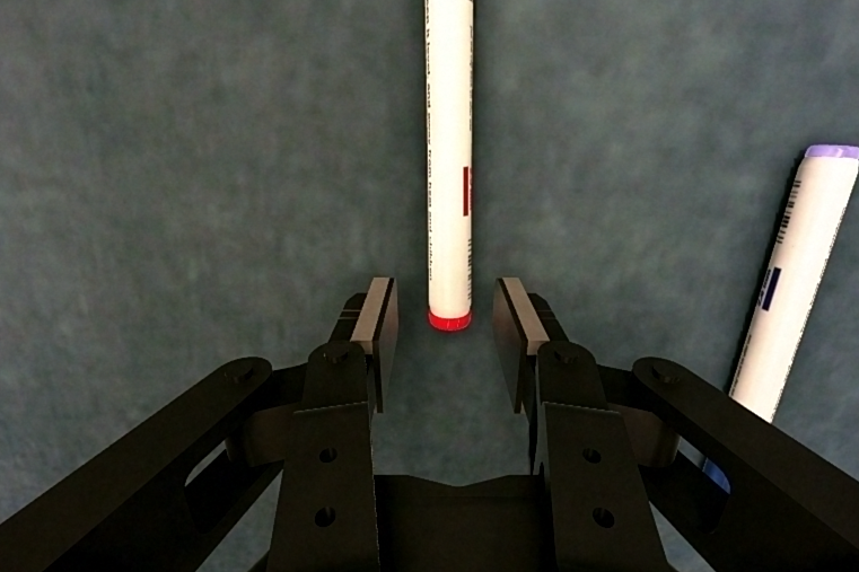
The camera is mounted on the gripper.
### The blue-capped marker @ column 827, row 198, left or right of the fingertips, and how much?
12.3 cm right.

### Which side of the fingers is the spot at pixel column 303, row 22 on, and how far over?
4.6 cm left.

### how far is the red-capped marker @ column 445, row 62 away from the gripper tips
7.6 cm.

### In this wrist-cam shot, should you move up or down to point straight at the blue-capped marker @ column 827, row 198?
Up.

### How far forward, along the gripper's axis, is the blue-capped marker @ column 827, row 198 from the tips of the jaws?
1.6 cm.

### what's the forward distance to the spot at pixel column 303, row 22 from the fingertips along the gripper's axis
4.0 cm.

